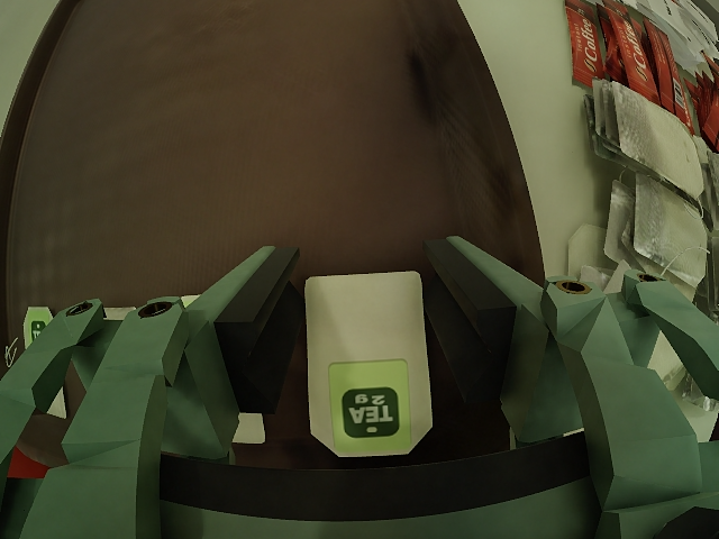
Tell me whether the white tea bag near (673,143) is closer to the camera than the coffee stick near (580,19).

yes

Tell me whether point (424,453) is closer to the camera than point (406,128).

yes

Guess how far point (342,239) is from the lens. In inches, please.

4.9 in

If you measured straight from point (387,182) to the coffee stick near (580,19) with a ruler, what would you get? In inches, please.

7.3 in

What depth would a depth sensor at the camera report for point (276,143)? In inches, please.

5.1 in

Does point (203,258) lie beyond 3 in of the camera?

yes

Can you tell how far point (387,182) is from the camera? In inches, please.

5.0 in

Is the camera more than 10 in away from point (152,271)?

no

